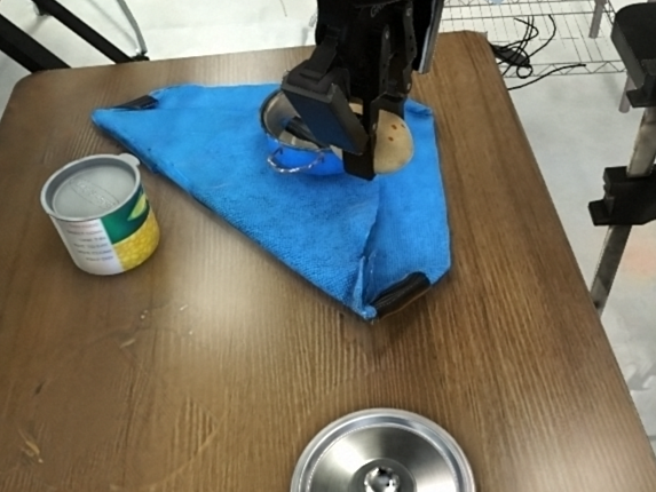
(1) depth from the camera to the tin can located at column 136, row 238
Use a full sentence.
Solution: From where the picture was taken, the tin can located at column 136, row 238 is about 0.494 m away.
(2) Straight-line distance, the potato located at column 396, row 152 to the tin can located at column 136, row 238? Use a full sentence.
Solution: Measured in 3D, the distance from the potato located at column 396, row 152 to the tin can located at column 136, row 238 is 0.191 m.
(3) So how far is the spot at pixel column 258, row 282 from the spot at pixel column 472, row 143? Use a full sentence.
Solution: The straight-line distance between the spot at pixel column 258, row 282 and the spot at pixel column 472, row 143 is 0.212 m.
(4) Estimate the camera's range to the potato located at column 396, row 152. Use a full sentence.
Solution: The camera is separated from the potato located at column 396, row 152 by 0.429 m.
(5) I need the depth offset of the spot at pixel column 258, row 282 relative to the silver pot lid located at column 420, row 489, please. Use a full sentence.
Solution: The spot at pixel column 258, row 282 is farther from the camera than the silver pot lid located at column 420, row 489 by 0.115 m.
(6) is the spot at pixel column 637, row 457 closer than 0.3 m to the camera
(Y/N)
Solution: N.
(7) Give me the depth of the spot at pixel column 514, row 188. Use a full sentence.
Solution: The scene depth at the spot at pixel column 514, row 188 is 0.530 m.
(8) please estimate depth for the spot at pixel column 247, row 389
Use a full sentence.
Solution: In this image, the depth of the spot at pixel column 247, row 389 is roughly 0.430 m.
